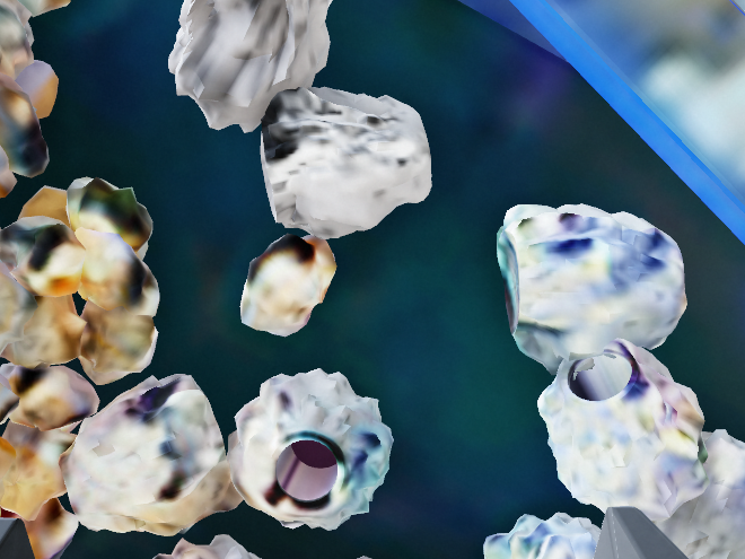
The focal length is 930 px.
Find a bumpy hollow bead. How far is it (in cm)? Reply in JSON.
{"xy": [645, 466], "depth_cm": 21.3}
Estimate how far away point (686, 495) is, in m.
0.221
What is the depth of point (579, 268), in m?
0.214
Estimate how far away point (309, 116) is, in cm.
21.8
